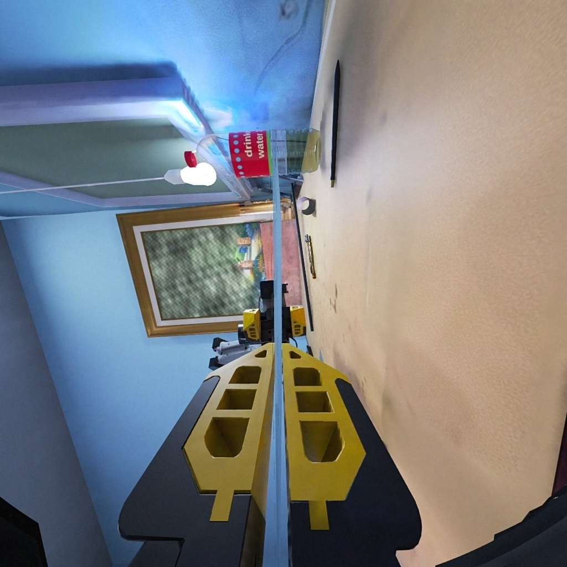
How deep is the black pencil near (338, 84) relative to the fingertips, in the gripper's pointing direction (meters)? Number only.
0.285
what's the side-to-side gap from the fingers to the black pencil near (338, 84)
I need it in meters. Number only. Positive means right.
0.077
